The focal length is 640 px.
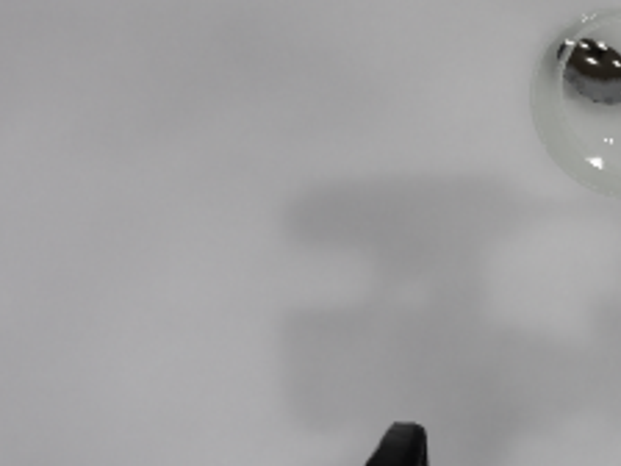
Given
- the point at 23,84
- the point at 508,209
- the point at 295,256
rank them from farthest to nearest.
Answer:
the point at 23,84 > the point at 295,256 > the point at 508,209

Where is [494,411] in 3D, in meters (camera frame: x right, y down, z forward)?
(0.083, 0.082, 0.274)

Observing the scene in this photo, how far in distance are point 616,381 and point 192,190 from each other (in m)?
0.219

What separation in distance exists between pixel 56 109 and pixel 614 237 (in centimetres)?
28.7

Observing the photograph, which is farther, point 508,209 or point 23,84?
point 23,84

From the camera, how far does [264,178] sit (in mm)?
297

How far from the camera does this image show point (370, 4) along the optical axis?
0.285 meters

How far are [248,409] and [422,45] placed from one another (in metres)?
0.189

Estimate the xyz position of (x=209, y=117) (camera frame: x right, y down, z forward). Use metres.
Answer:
(-0.049, -0.055, 0.303)

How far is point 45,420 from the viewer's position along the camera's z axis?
1.079ft

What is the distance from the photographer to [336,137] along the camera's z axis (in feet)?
0.947

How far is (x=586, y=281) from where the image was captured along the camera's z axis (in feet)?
0.865

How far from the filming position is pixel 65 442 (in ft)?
1.070

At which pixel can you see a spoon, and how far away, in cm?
(591, 56), 25.5 cm

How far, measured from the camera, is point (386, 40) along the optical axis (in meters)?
0.283

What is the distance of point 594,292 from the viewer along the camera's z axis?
263 millimetres

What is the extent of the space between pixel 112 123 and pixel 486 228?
192 millimetres
